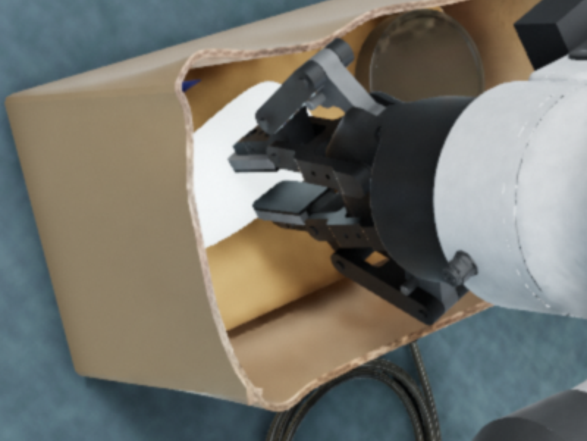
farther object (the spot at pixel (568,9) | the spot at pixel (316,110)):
the spot at pixel (316,110)
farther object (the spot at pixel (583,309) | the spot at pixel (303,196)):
the spot at pixel (303,196)
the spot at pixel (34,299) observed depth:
1013 mm
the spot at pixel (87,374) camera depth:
1015 mm
